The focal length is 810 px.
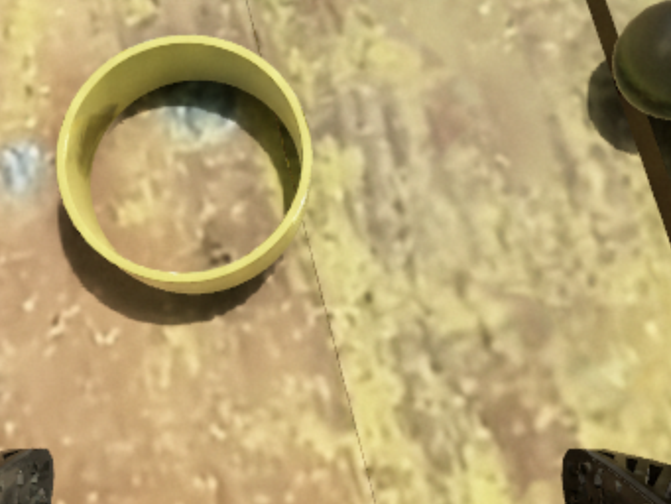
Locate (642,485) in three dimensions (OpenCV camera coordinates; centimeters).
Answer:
(3.3, 2.5, 9.0)

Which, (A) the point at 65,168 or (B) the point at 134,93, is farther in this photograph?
(B) the point at 134,93

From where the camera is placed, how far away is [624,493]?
0.301 ft

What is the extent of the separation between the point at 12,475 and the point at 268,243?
77 millimetres

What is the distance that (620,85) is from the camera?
0.583 ft

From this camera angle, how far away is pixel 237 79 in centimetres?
18.0

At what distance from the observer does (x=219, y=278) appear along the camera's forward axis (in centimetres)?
16.0

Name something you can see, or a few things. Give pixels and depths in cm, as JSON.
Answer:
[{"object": "yellow ring", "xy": [109, 103], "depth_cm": 17.4}]

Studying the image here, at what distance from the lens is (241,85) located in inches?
7.20

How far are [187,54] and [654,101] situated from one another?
3.88 inches

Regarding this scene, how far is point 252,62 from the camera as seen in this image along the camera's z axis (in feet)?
0.540

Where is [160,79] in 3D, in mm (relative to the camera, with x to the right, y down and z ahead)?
(-40, -39, 180)

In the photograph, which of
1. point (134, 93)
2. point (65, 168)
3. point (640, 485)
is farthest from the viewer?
point (134, 93)

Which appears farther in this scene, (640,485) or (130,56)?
(130,56)

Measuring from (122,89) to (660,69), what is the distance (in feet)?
0.370

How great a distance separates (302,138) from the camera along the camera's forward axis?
16.4cm

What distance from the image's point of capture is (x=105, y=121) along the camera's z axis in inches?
7.02
